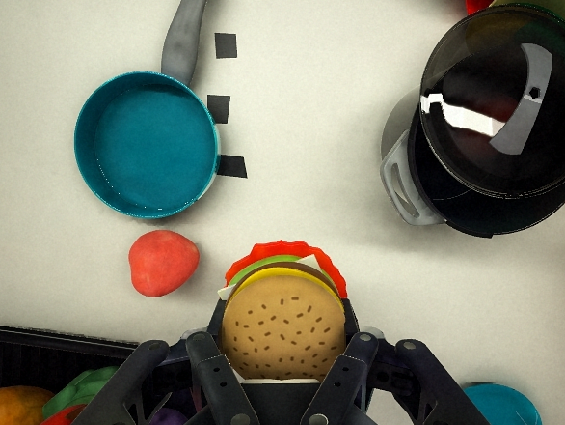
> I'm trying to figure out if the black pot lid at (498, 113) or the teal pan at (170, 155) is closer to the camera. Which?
The black pot lid.
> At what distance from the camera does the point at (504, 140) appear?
Approx. 7.6 in.
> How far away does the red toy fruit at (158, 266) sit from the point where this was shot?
Approx. 10.5 in.
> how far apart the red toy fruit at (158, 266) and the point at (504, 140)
Approx. 9.6 in.
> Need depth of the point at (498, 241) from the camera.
Approx. 11.9 in.
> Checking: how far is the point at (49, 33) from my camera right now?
Approx. 11.7 in.
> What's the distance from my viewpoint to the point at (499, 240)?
Approx. 11.9 in.
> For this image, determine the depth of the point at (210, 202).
Approx. 12.2 in.
